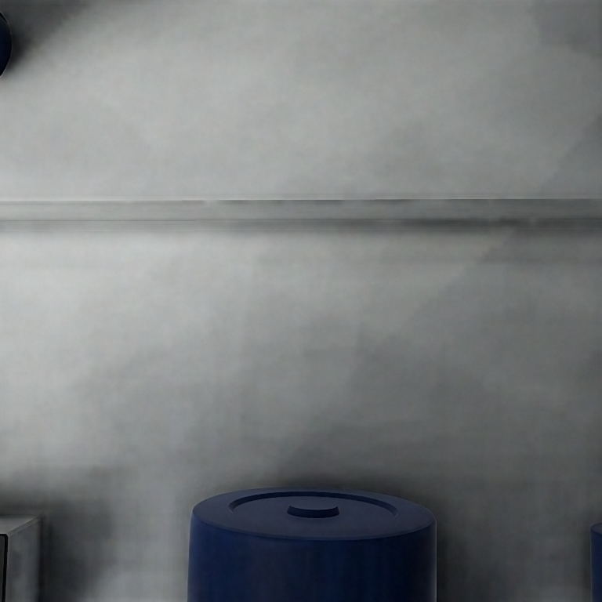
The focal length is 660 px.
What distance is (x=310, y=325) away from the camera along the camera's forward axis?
4.35 inches

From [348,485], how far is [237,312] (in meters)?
0.034

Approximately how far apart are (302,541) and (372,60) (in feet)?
0.229

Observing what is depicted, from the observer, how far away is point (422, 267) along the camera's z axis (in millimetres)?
111

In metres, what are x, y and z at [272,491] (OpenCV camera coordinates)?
(-0.004, 0.030, 0.102)

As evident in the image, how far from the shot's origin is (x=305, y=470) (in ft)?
0.355

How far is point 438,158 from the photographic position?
0.324 feet

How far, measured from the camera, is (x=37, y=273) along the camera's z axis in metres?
0.113

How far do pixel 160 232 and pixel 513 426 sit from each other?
2.65 inches

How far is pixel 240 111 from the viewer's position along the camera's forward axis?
100 mm

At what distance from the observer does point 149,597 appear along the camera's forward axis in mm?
107

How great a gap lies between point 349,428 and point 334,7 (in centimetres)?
6.7

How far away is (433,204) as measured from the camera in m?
0.101

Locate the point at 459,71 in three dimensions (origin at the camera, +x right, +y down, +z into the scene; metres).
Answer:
(0.024, -0.035, 0.100)

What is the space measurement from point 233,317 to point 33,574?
5.2 centimetres

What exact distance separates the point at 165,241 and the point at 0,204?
26 mm

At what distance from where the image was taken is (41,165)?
0.100m

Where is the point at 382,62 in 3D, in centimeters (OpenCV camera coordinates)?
(1.3, -3.6, 10.1)
